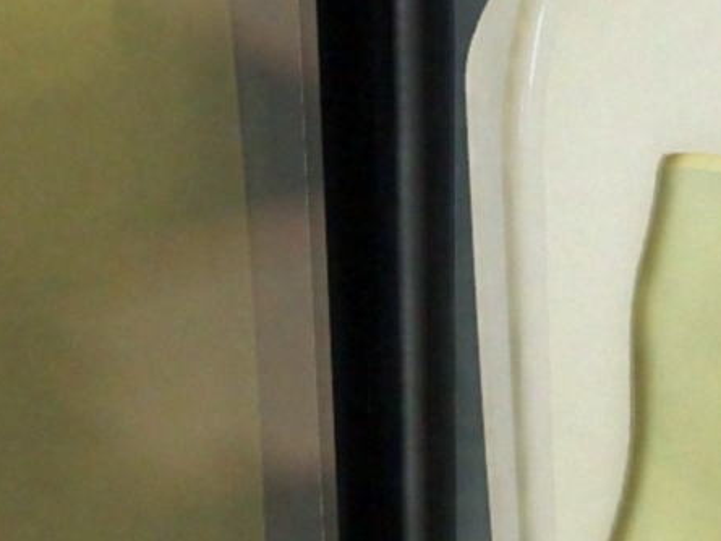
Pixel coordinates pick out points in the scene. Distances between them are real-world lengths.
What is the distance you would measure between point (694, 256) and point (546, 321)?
43 mm

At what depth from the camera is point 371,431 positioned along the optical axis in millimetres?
214

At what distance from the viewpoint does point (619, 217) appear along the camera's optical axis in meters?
0.103

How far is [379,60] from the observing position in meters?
0.190

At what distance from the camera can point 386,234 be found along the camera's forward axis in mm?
199

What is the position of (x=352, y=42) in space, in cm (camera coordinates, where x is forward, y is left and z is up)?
(19.1, 0.1, 3.4)

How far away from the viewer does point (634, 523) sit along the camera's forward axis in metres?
0.113

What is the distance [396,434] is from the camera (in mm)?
211

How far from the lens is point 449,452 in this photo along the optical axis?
0.700ft

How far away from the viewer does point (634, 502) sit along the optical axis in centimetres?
11.4

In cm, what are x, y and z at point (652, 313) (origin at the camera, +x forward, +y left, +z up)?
(10.7, -2.5, -0.4)

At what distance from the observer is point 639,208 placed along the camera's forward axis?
0.348 ft

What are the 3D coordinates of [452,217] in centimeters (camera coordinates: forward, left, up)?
(20.0, -1.5, 0.8)
